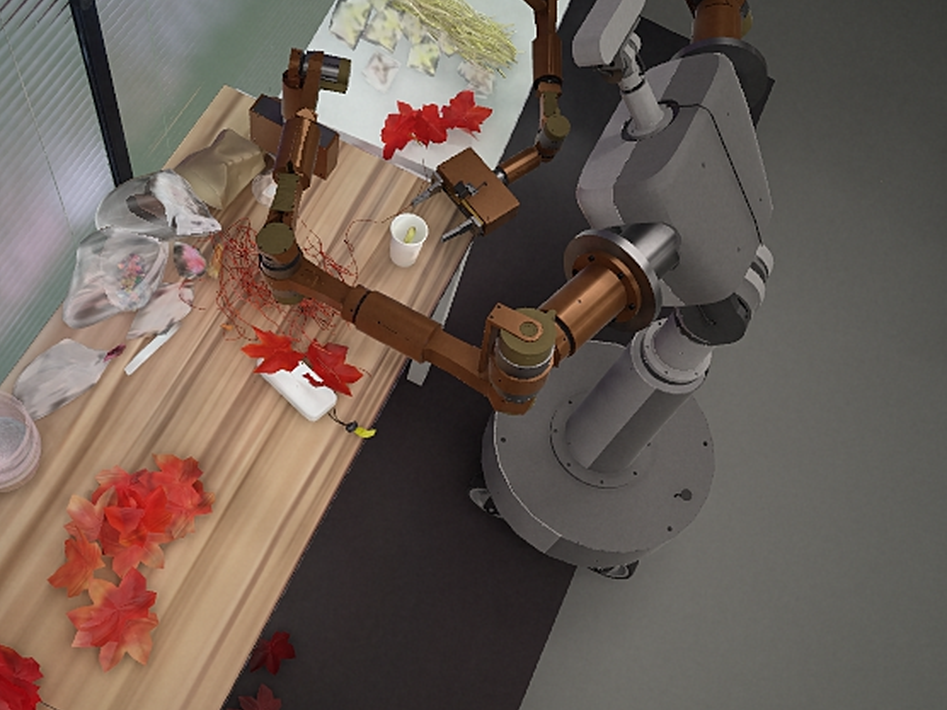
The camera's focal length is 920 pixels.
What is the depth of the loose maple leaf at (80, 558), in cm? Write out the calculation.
Real size ≈ 8.7 cm
Opposite edges: (59, 587), (92, 543)
Size in pixels = sqrt((92 - 59)^2 + (587 - 543)^2) = 55 px
Depth = focal length * real size / size in pixels = 920 * 8.7 / 55 = 145.5 cm
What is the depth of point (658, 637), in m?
2.388
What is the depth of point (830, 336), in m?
2.822
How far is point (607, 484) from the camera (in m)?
2.137
